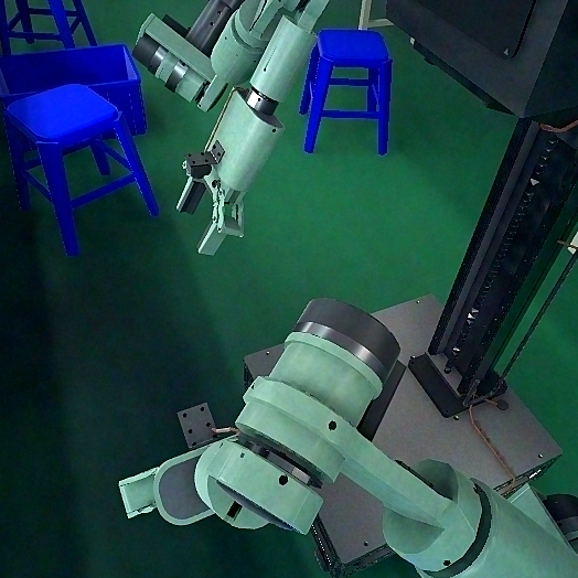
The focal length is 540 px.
Input: how far apart the spot at pixel column 468, row 420 and the spot at pixel column 447, row 289
Report lengths in m. Roughly is fine.
Output: 0.9 m
Input: Depth estimate for the spot at pixel column 367, row 114, please. Report lengths in m. Roughly is fine.
Output: 2.5 m
Input: Report the depth value at the spot at pixel column 468, row 420. Report lengths in m. Roughly is fine.
Output: 1.3 m
Input: Checking: how far is the spot at pixel column 447, row 289 from my camera right now? Report lengths in m. Roughly is fine.
Output: 2.0 m
